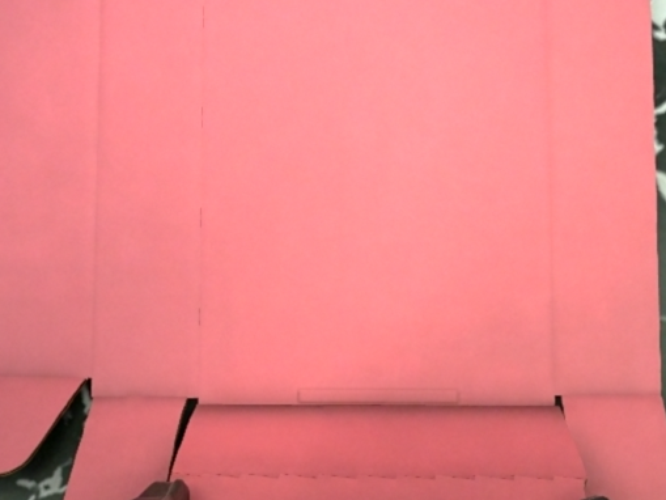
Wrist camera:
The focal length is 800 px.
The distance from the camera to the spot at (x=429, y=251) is 17 cm.
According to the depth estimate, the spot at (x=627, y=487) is 16 cm from the camera.
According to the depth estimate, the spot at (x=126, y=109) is 18 cm from the camera.
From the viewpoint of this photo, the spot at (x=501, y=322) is 17 cm away.
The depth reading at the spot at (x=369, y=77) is 18 cm.
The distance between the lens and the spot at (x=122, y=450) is 17 cm.
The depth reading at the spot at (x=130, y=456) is 17 cm.
